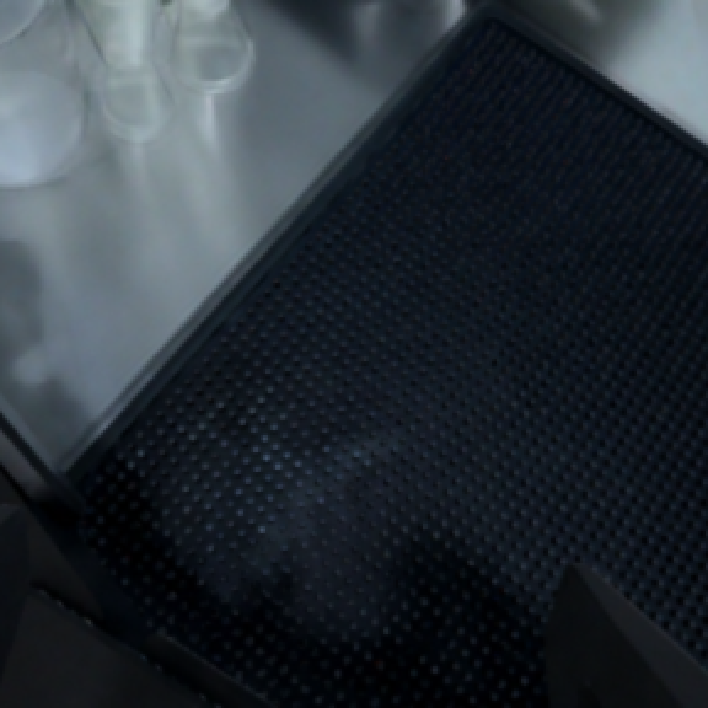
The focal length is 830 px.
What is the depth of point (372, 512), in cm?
36.6
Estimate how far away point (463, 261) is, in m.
0.40
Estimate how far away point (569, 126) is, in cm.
43.7
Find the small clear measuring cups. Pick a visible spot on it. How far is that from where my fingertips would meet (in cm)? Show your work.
Where the fingertips would meet: pixel (294, 570), depth ≈ 11.2 cm
Small clear measuring cups: pixel (224, 55), depth ≈ 41.1 cm
Ahead = object depth − fingertip depth = 41.1 − 11.2 = 29.9 cm
Right of the fingertips ≈ -5.2 cm
Down from the fingertips ≈ -17.7 cm
Total distance = √(ahead² + right² + down²) = √(29.9² + (-5.2)² + (-17.7)²) = 35.1 cm
